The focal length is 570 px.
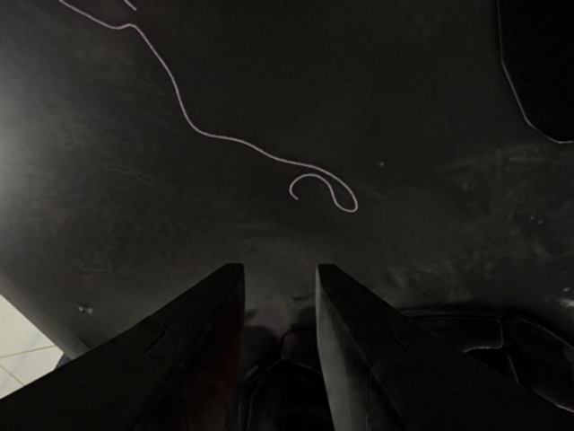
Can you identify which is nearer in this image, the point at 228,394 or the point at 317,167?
the point at 228,394

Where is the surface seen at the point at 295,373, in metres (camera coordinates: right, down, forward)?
(0.006, 0.110, 0.398)

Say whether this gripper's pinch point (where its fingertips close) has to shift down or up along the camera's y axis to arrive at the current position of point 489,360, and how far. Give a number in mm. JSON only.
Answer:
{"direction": "down", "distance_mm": 83}

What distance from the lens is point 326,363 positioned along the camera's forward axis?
11.3cm

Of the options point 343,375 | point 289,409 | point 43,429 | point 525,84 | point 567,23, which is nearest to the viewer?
point 43,429

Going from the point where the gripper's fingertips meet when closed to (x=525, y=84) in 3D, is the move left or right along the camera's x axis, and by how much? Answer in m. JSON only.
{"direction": "right", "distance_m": 0.111}

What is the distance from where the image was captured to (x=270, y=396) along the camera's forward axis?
0.399 m

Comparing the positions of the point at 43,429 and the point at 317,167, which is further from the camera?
the point at 317,167

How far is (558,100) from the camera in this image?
0.265m

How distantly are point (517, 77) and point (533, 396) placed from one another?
8.75 inches

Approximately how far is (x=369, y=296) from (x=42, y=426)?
0.061 m

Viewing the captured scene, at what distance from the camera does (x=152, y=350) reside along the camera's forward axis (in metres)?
0.081

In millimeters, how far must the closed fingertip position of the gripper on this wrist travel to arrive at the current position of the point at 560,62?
189

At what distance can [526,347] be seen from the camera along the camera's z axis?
0.387 m

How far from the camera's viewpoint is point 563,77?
0.841 feet

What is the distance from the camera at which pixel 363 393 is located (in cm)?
8.3

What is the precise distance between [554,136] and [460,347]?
161 mm

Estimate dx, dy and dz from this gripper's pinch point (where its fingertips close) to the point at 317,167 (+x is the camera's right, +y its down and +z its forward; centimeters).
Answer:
(1.7, -3.9, 16.8)

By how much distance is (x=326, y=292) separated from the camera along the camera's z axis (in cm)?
10.9

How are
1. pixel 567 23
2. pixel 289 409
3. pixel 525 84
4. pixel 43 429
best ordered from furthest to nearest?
pixel 289 409, pixel 525 84, pixel 567 23, pixel 43 429

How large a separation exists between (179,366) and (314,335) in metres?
0.321

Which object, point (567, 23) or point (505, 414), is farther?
point (567, 23)

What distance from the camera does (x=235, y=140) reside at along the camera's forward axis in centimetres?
28.9

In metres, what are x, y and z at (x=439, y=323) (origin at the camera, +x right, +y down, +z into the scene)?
(0.100, 0.071, 0.376)

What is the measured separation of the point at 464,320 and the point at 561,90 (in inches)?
6.72

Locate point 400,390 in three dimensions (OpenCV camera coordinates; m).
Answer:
(0.014, 0.021, 0.070)
